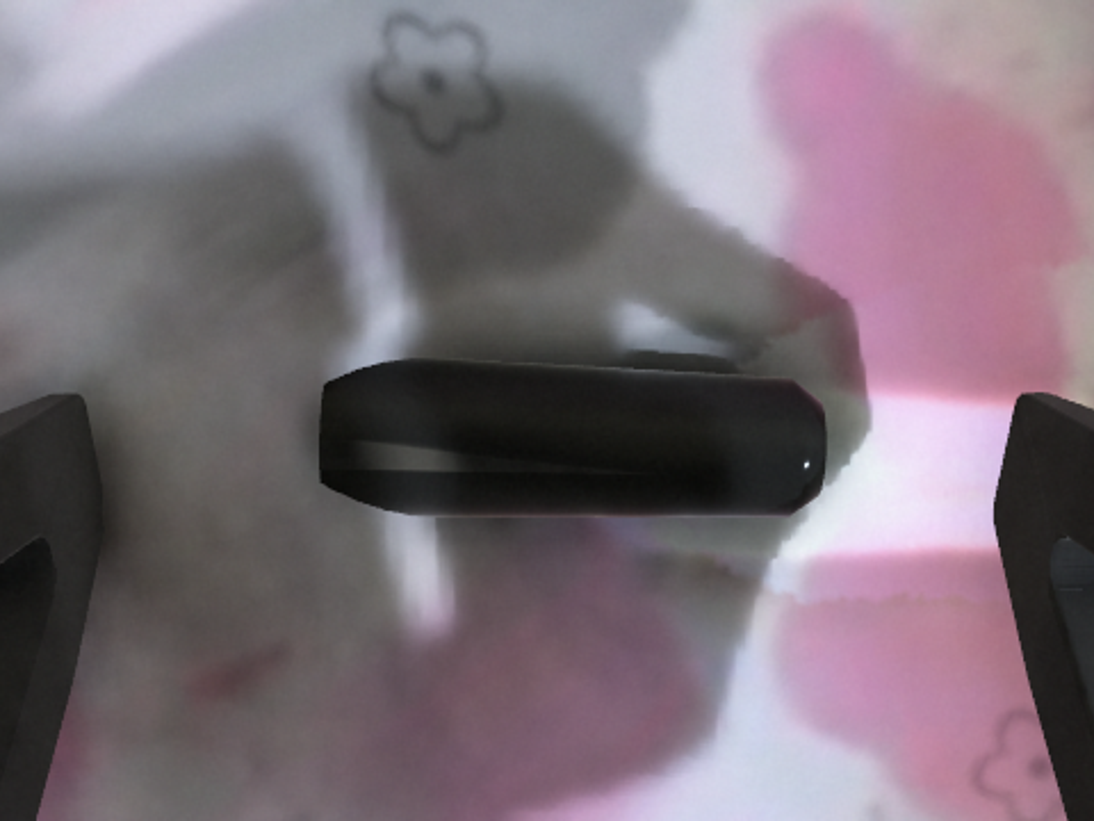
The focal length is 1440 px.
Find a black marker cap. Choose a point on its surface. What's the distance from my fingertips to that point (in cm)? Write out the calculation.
Where the fingertips would meet: pixel (549, 453), depth ≈ 13.4 cm
Black marker cap: pixel (611, 441), depth ≈ 14.0 cm
Ahead = object depth - fingertip depth = 14.0 - 13.4 = 0.6 cm
Right of the fingertips ≈ 0.6 cm
Down from the fingertips ≈ -0.1 cm
Straight-line distance = √(ahead² + right² + down²) = √(0.6² + 0.6² + (-0.1)²) = 0.9 cm
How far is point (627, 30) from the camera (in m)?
0.144
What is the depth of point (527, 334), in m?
0.151
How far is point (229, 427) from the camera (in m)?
0.138
